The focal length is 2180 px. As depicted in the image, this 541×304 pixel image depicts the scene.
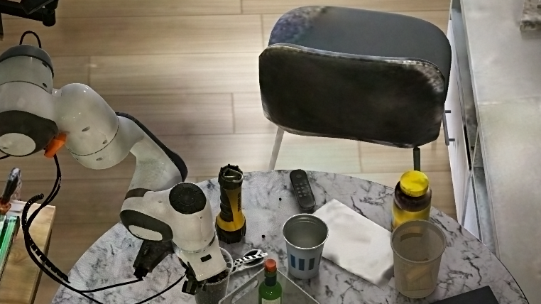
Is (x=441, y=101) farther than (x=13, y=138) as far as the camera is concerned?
Yes

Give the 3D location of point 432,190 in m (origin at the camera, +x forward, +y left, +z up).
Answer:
(5.746, -0.429, -0.102)

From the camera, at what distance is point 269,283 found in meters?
4.436

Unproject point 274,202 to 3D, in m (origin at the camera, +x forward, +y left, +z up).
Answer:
(4.755, -0.009, -0.111)

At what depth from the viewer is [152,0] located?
6196 mm

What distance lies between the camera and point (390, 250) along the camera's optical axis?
466.7cm

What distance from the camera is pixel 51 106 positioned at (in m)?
3.940

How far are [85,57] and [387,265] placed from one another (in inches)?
65.75

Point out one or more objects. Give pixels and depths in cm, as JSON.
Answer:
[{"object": "translucent plastic container", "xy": [419, 276], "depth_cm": 452.1}, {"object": "black remote", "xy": [307, 204], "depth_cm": 473.5}, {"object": "chair", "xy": [367, 75], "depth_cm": 500.7}, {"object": "grey cup", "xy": [304, 264], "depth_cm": 456.9}, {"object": "green bottle", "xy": [266, 288], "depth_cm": 445.3}, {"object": "black yellow torch", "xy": [231, 227], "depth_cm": 463.8}]

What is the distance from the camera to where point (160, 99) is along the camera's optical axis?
594.2 centimetres

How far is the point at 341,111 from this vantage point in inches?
203.10

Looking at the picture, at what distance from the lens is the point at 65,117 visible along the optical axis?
155.26 inches

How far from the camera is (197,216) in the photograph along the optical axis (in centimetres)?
414.4

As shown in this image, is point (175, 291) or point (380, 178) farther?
point (380, 178)

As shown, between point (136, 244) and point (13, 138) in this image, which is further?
point (136, 244)

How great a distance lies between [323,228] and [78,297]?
0.535 metres

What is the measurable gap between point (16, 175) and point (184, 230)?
24.04 inches

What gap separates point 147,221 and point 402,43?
1.464m
